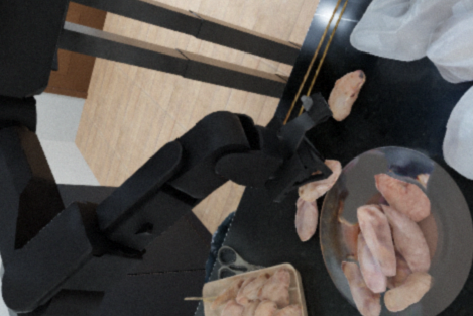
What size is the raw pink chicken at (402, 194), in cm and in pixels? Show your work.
Actual size: about 8.7 cm
Endpoints: (374, 176), (429, 212)
Apparent size = sqrt((429 - 374)^2 + (212 - 176)^2) = 66 px
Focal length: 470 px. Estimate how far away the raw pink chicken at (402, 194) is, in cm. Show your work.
Depth = focal length * actual size / apparent size = 470 * 8.7 / 66 = 62.0 cm
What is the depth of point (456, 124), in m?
0.55
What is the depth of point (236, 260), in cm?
91.9
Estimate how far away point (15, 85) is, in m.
0.79
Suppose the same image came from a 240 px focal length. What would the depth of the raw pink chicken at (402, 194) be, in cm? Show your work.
Depth = focal length * actual size / apparent size = 240 * 8.7 / 66 = 31.6 cm
